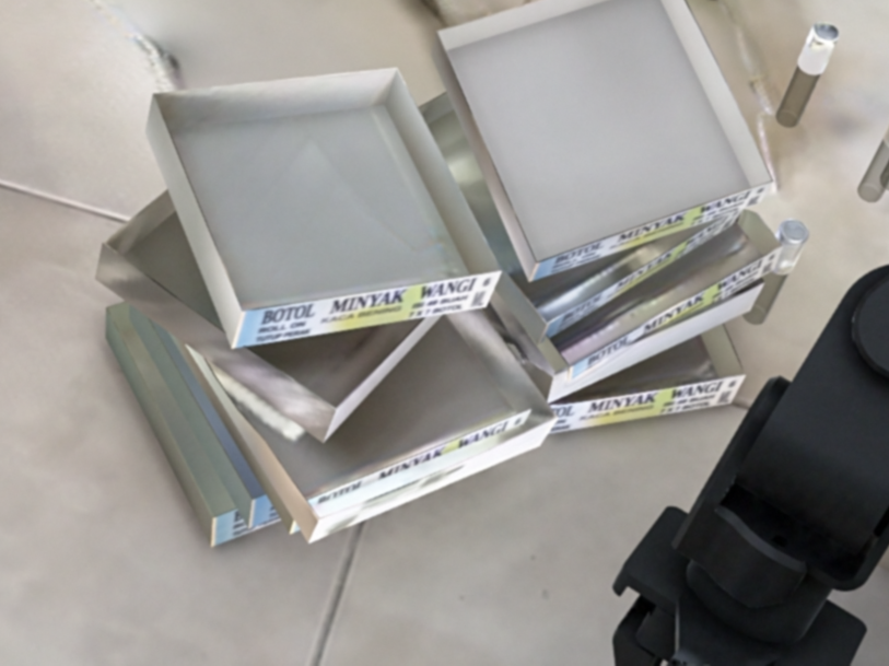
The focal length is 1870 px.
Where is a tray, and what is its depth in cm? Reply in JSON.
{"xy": [308, 163], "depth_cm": 100.5}
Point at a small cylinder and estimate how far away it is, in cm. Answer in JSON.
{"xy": [823, 41], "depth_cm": 115.9}
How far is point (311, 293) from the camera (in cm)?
94.6
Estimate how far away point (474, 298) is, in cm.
95.9
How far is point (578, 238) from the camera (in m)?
1.03
